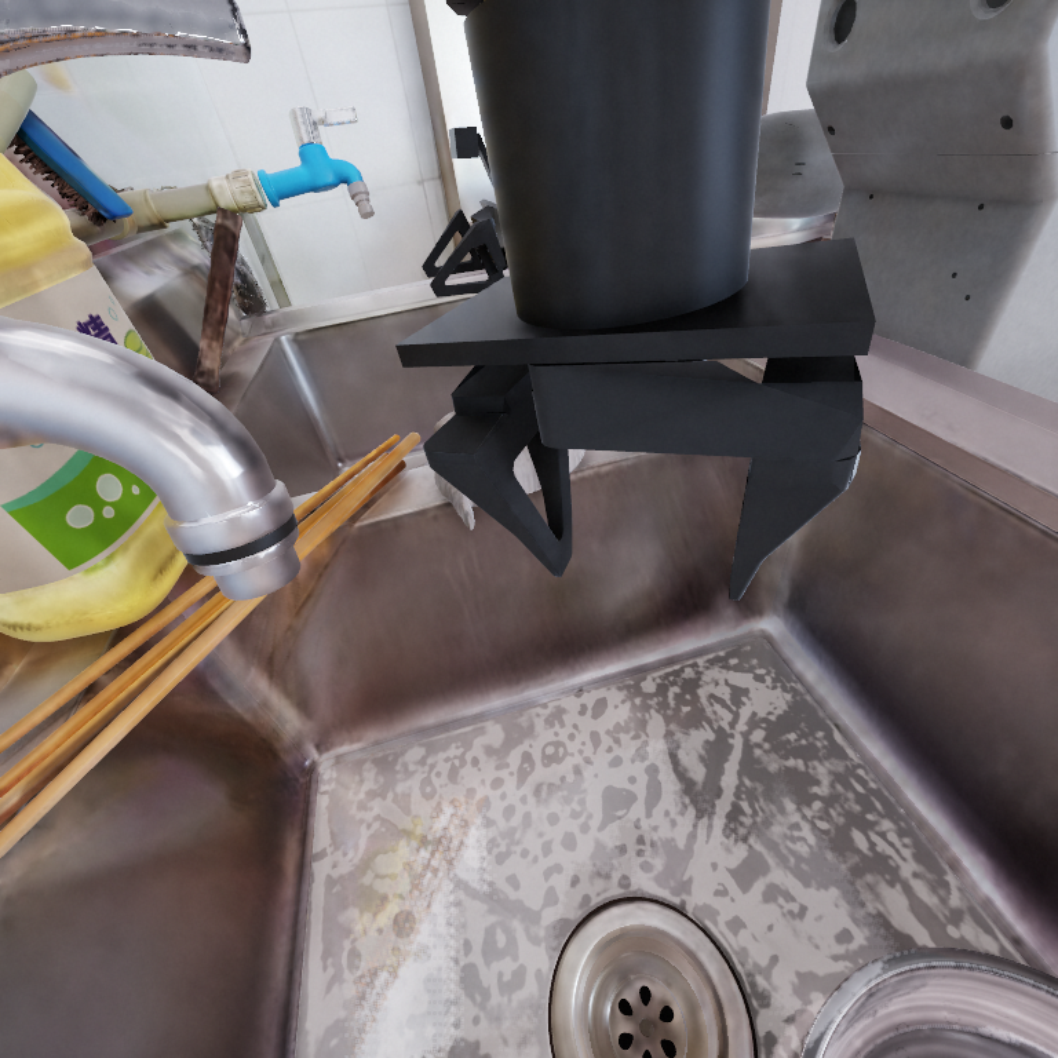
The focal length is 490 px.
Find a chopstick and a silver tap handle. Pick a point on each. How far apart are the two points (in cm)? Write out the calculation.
Chopstick: at (142, 703), depth ≈ 20.3 cm
Silver tap handle: at (309, 132), depth ≈ 46.1 cm
Gap in the image plane ≈ 44.7 cm
Depth gap = 46.1 − 20.3 = 25.8 cm
Total distance = √(gap in the image plane² + depth gap²) = √(44.7² + 25.8²) = 51.6 cm
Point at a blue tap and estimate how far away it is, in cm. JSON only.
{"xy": [316, 163], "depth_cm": 46.7}
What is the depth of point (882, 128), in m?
0.373
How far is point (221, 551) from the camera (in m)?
0.083
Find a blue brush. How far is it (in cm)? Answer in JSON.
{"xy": [72, 183], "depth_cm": 36.7}
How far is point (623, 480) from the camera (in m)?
0.331
